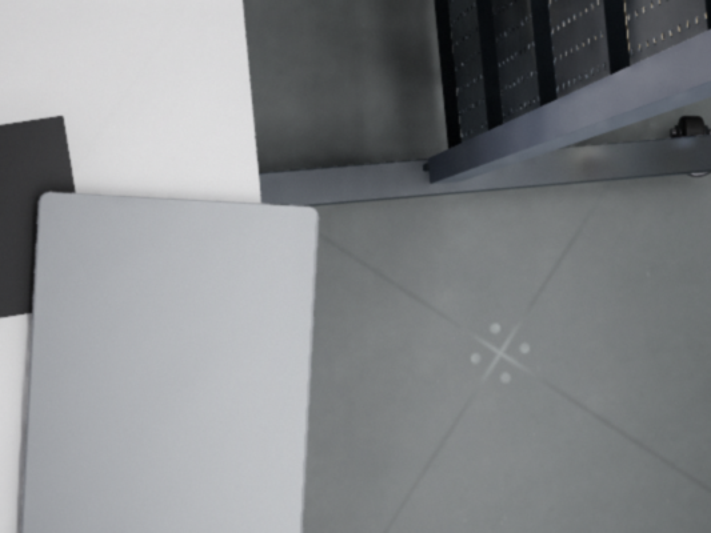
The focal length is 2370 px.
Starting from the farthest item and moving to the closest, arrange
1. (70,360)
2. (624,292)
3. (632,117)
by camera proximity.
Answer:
(624,292) > (70,360) > (632,117)

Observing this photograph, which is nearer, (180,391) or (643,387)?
(180,391)

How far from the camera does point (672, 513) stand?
280.4 centimetres

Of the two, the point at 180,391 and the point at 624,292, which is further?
the point at 624,292

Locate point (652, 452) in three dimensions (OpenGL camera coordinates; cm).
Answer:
(35.1, -22.0, -280.3)

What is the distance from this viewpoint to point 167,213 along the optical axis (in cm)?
210.6

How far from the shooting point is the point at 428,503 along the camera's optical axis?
9.115ft

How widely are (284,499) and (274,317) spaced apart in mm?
162

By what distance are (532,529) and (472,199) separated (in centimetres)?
39.5

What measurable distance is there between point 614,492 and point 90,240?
36.61 inches

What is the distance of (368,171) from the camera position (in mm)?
2677

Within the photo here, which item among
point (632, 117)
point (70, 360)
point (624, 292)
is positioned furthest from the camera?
point (624, 292)

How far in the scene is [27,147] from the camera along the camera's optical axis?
6.925 feet

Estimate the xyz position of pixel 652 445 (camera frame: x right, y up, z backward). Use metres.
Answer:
(0.351, -0.212, -2.803)

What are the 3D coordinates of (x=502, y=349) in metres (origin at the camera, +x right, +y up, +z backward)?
(0.172, -0.098, -2.788)

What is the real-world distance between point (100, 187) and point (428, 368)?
756 mm

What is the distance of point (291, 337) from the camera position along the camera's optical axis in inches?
83.32

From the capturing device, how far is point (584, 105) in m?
1.744

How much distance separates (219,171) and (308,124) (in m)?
0.651

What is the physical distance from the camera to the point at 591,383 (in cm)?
279.7

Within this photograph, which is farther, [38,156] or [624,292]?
[624,292]

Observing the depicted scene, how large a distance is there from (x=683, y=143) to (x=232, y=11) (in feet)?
2.493

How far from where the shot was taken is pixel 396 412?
109.30 inches
